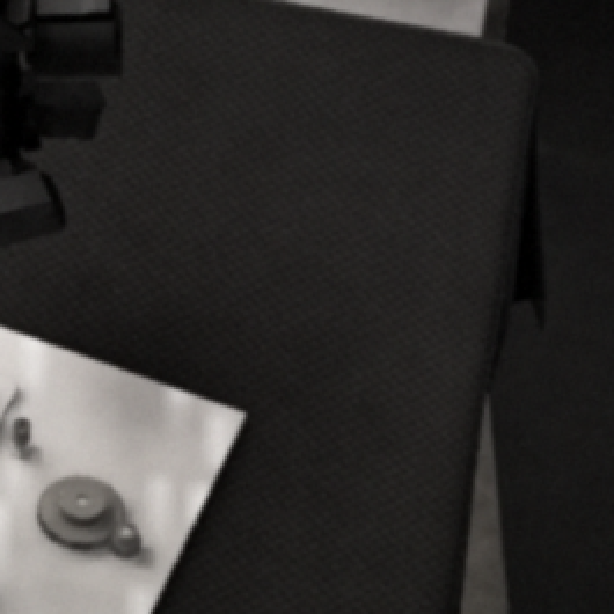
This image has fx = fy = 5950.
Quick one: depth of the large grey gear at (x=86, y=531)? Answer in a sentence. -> The z-distance from the camera to the large grey gear at (x=86, y=531) is 4.26m.
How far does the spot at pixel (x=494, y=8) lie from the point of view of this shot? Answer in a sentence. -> The estimated depth of the spot at pixel (x=494, y=8) from the camera is 5.77m.
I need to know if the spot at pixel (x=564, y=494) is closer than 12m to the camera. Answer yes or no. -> Yes
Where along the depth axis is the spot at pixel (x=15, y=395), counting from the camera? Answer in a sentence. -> Seen from the camera, the spot at pixel (x=15, y=395) lies at a depth of 4.35m.
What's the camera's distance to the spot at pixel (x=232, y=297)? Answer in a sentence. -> The spot at pixel (x=232, y=297) appears at a camera distance of 4.44m.
